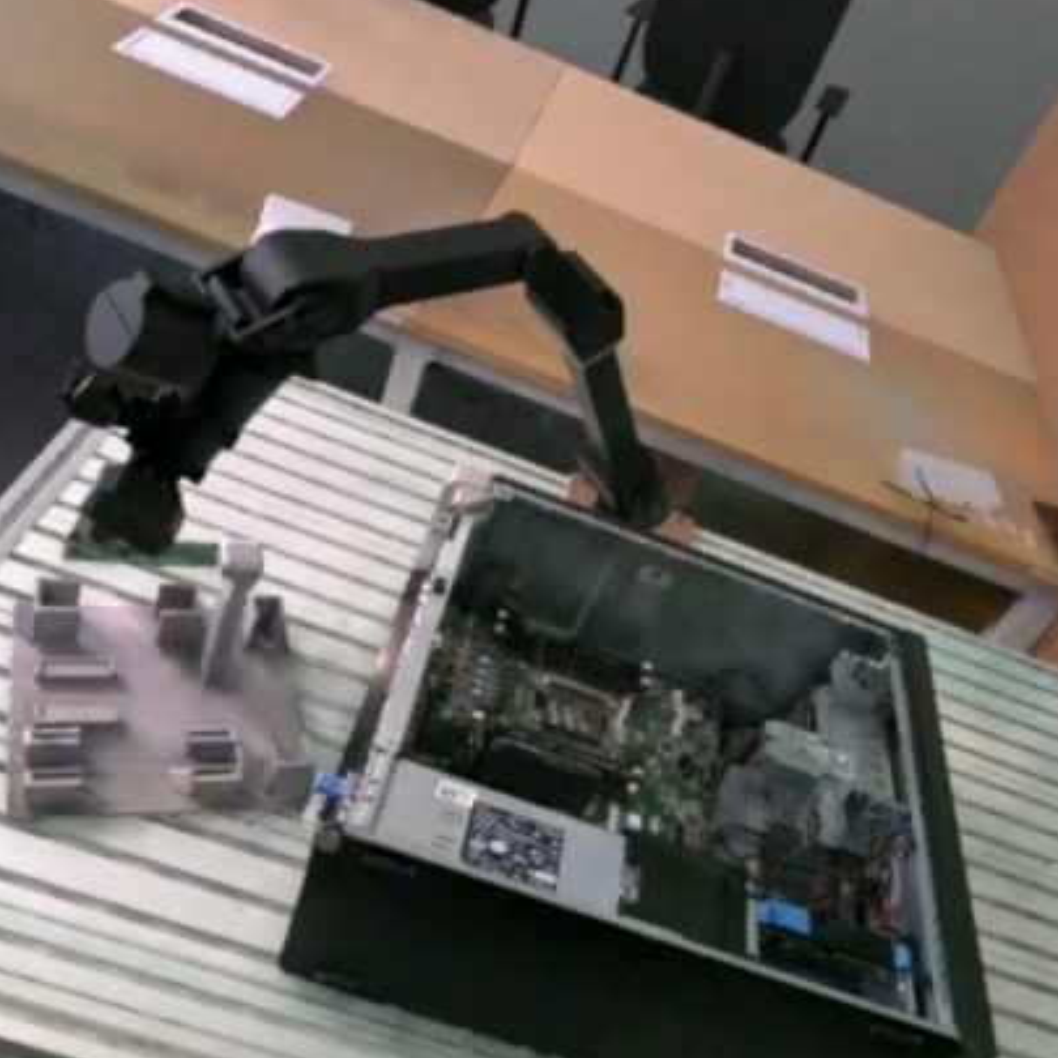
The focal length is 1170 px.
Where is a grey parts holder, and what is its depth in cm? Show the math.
Pixel: (144, 709)
Edges: (10, 686), (295, 672)
Apparent size = √((295 - 10)² + (686 - 672)²) = 285 px
Actual size ≈ 21.9 cm
Distance = focal length × actual size / apparent size = 1170 × 21.9 / 285 = 89.9 cm
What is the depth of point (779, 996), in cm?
75.3
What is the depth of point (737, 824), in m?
1.044
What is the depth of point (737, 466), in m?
1.735
